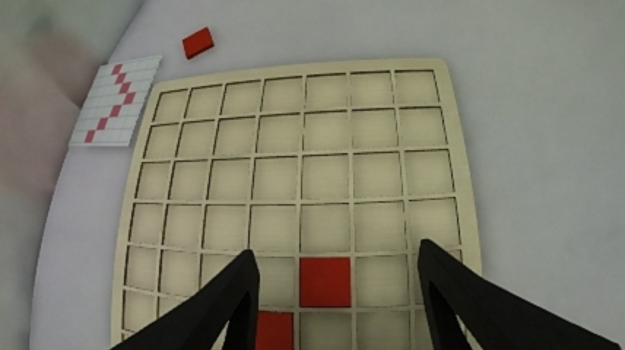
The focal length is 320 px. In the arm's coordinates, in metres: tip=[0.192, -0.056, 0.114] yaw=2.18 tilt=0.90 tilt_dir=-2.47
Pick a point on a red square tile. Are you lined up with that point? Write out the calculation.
Red square tile: at (323, 288)
Going straight down, the gripper lands at: (346, 267)
Gap right in the image ≈ -0.012 m
Gap up in the image ≈ -0.010 m
Image right, in the arm's axes = (cos(yaw), sin(yaw)) = (cos(2.18), sin(2.18)) = (-0.572, 0.820)
Image up, in the arm's axes = (-sin(yaw), cos(yaw)) = (-0.820, -0.572)
Move = gap right · image right + gap up · image up = -0.012 · (-0.572, 0.820) + (-0.010) · (-0.820, -0.572) = (0.015, -0.004) m
New position = tip + move = (0.192, -0.056) + (0.015, -0.004) = (0.207, -0.060) m
Length of the move = √(0.015² + (-0.004)²) = 0.016 m
Lined up (within 0.02 m)? 0.016 < 0.02, so yes
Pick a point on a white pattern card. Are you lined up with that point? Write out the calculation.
White pattern card: at (108, 96)
Going straight down, the gripper lands at: (346, 267)
Gap right in the image ≈ -0.206 m
Gap up in the image ≈ 0.143 m
Image right, in the arm's axes = (cos(yaw), sin(yaw)) = (cos(2.18), sin(2.18)) = (-0.572, 0.820)
Image up, in the arm's axes = (-sin(yaw), cos(yaw)) = (-0.820, -0.572)
Move = gap right · image right + gap up · image up = -0.206 · (-0.572, 0.820) + 0.143 · (-0.820, -0.572) = (0.001, -0.251) m
New position = tip + move = (0.192, -0.056) + (0.001, -0.251) = (0.193, -0.307) m
Length of the move = √(0.001² + (-0.251)²) = 0.251 m
Lined up (within 0.02 m)? 0.251 ≥ 0.02, so no
